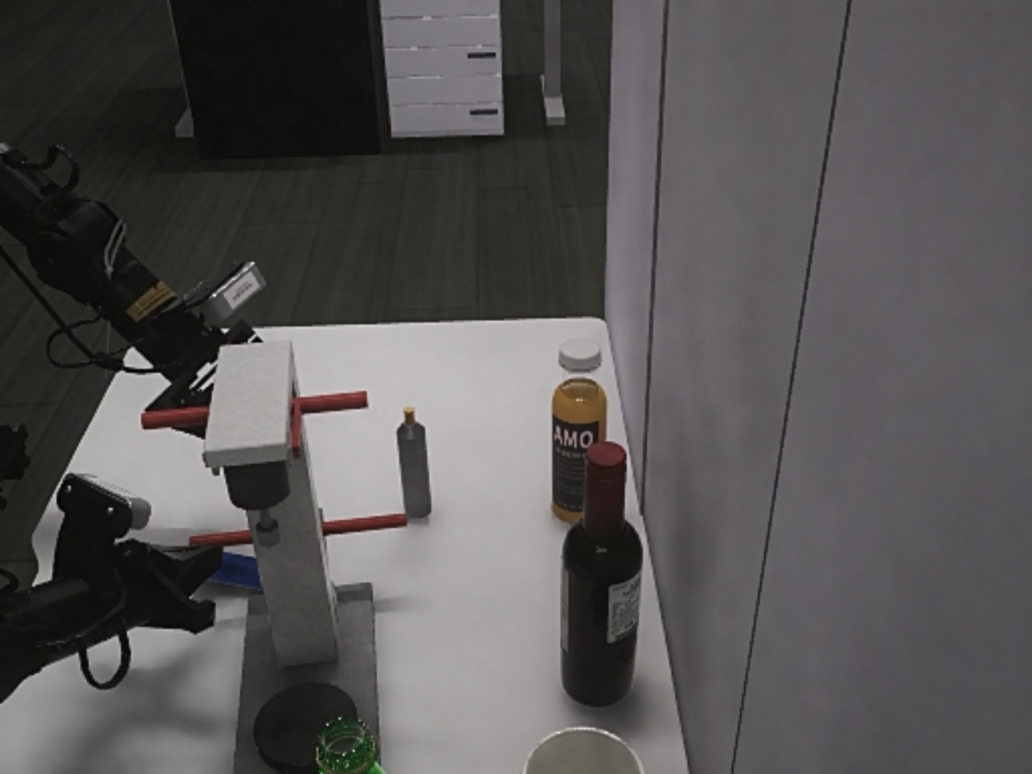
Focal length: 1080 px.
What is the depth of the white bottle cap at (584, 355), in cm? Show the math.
True span ≈ 3.9 cm
Opposite edges: (558, 355), (602, 355)
Span in the image = 602 - 558 = 44 px
Distance from the camera = focal length · true span / span in the image = 1080 · 3.9 / 44 = 95.7 cm
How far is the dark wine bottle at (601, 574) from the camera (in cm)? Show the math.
True span ≈ 6.0 cm
Opposite edges: (560, 574), (640, 574)
Span in the image = 640 - 560 = 80 px
Distance from the camera = focal length · true span / span in the image = 1080 · 6.0 / 80 = 81.0 cm
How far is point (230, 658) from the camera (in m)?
0.932
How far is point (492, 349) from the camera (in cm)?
134.2
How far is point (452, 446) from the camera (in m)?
1.177
